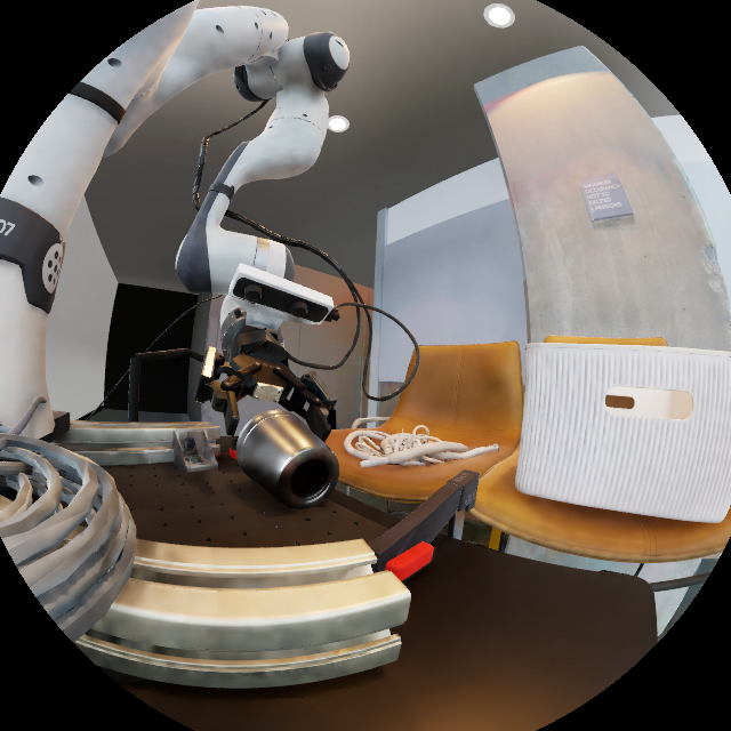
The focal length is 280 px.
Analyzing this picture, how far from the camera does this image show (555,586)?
3.76 inches

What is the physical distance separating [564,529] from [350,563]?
9.57 inches

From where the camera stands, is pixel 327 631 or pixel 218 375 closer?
pixel 327 631

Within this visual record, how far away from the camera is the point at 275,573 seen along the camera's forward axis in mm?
69

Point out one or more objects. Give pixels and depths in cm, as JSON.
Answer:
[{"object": "white plastic storage basket", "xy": [563, 407], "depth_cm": 22.0}, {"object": "thick white rope", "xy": [444, 447], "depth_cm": 46.3}, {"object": "steel cup", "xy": [279, 447], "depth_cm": 19.5}]

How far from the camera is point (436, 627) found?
8.4 cm

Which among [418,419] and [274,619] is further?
[418,419]

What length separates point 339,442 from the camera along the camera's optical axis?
608 mm

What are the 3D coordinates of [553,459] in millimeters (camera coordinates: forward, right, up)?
(220, 186, -93)

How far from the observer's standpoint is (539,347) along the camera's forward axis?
0.794 ft

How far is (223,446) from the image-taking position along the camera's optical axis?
398mm

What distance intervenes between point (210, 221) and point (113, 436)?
0.300 metres

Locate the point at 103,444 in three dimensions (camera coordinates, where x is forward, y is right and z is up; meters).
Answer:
(0.185, -0.267, -0.081)

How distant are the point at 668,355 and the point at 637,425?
71mm

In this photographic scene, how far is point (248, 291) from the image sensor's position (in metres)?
0.287

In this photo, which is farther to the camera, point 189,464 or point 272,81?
point 272,81

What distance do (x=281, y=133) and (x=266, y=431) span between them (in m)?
0.430

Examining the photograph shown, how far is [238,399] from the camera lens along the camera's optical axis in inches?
10.17
